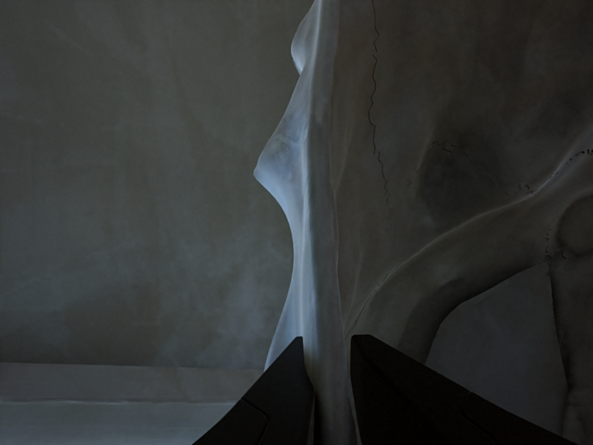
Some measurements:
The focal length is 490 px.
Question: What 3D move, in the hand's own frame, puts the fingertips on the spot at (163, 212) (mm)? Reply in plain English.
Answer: It's 117mm to the left, 40mm down and 350mm forward.

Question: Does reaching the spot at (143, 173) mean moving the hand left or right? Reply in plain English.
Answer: Left, no doubt.

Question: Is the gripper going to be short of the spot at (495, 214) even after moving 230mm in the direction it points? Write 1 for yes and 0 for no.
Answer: 0

